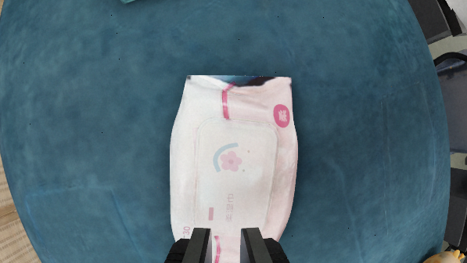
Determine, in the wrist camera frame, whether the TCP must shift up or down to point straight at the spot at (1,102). up
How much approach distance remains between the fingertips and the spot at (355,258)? 110 millimeters
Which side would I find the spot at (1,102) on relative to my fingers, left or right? left
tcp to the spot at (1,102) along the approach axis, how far 113 millimeters
